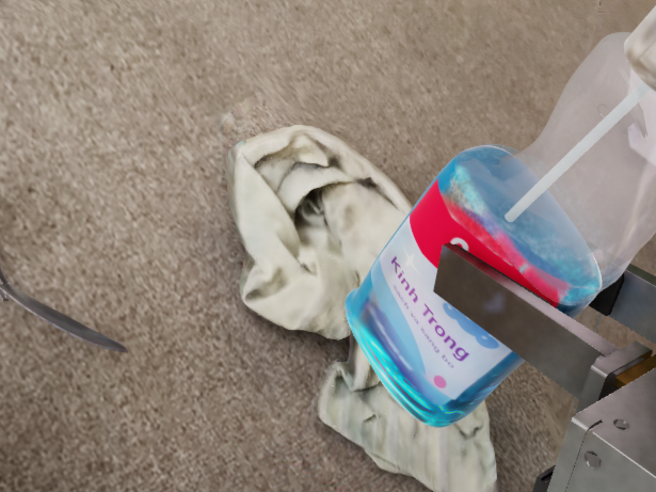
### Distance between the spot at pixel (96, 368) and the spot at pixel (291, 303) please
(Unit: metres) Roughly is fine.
0.12 m

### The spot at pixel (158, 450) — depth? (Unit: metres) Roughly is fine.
0.44 m

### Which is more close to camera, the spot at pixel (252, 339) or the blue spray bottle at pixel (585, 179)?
the blue spray bottle at pixel (585, 179)

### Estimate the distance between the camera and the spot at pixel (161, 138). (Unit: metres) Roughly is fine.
0.58 m

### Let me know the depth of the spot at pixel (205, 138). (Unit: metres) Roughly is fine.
0.60 m

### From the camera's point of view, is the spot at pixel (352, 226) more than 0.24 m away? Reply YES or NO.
YES

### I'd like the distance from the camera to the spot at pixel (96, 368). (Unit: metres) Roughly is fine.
0.46 m

